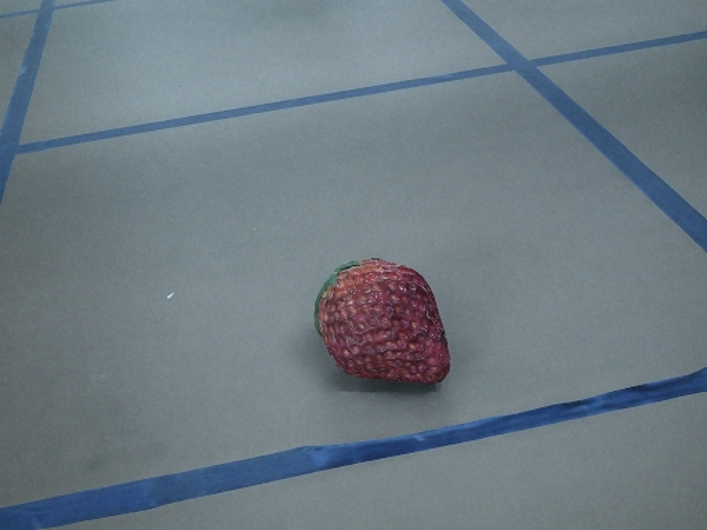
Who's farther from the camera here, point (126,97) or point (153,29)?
Point (153,29).
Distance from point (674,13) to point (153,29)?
29.2 centimetres.
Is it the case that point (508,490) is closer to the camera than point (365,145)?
Yes.
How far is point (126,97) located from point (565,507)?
33.4 centimetres.
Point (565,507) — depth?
21.8 centimetres.
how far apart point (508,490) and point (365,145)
20.4 centimetres.
